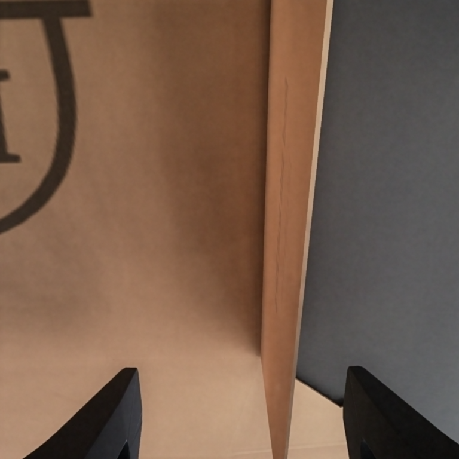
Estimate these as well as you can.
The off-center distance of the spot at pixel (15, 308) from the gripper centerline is 5 cm left.
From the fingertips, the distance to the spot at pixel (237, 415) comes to 4 cm.
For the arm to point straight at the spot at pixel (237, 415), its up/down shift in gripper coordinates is 3 cm down.
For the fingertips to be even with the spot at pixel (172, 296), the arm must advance 1 cm.
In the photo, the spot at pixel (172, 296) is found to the left of the gripper.
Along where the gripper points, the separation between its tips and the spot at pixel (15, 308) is 1 cm.
